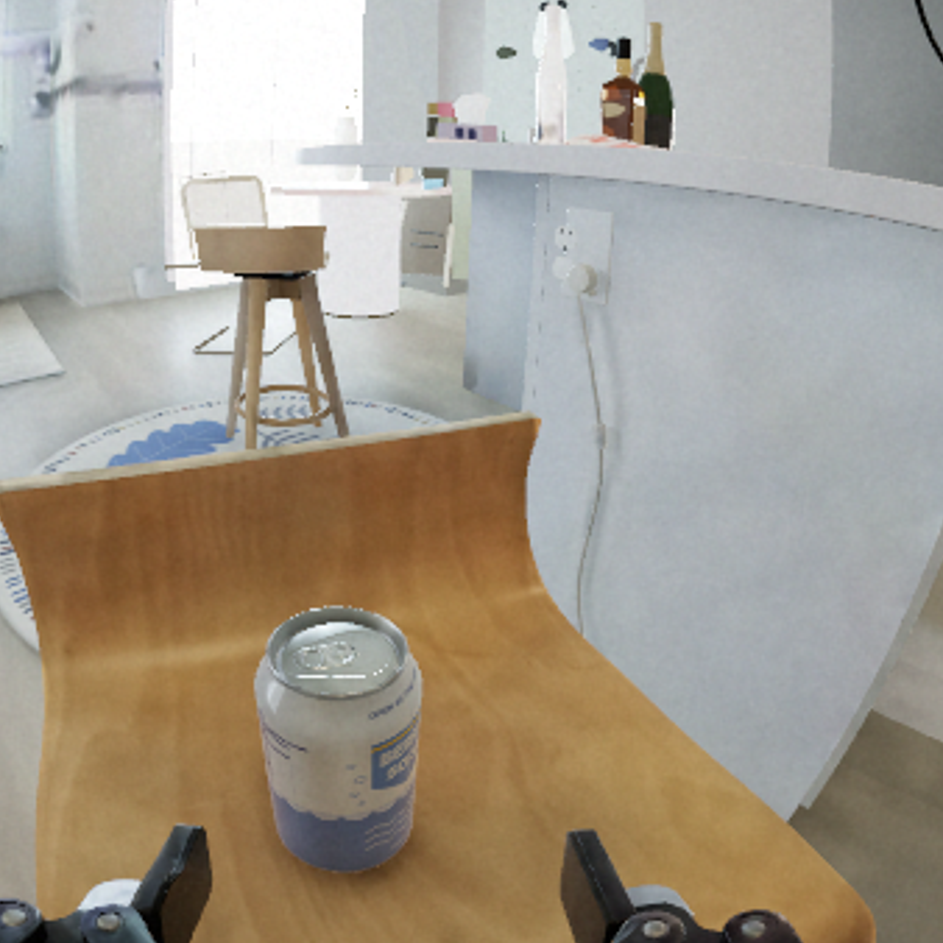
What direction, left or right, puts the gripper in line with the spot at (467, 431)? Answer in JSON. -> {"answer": "right"}
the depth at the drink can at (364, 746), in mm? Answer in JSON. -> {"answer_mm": 210}
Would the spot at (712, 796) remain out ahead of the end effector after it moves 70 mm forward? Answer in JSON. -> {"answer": true}
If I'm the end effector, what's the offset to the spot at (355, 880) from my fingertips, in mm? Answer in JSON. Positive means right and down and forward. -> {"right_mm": -16, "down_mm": 101, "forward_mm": 106}
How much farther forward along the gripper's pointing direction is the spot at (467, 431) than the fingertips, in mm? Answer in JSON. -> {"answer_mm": 276}
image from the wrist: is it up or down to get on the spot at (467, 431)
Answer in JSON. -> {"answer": "up"}
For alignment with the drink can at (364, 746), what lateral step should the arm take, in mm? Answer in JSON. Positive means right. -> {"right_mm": -9}
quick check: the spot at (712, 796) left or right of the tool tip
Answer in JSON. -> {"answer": "right"}
